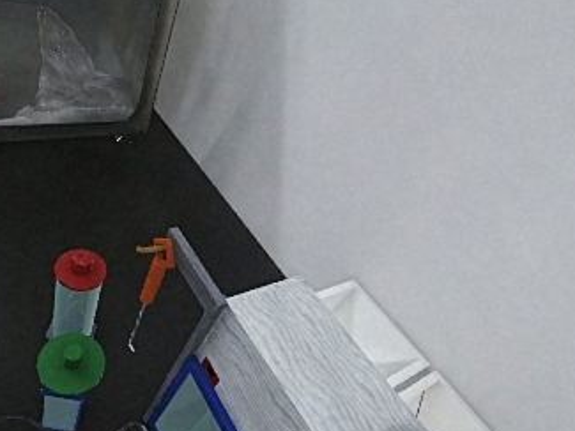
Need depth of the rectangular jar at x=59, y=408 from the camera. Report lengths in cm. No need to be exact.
33 cm

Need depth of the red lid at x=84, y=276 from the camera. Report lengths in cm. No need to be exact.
38 cm

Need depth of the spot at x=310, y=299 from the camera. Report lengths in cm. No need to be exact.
34 cm

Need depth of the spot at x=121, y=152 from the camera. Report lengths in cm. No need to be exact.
80 cm

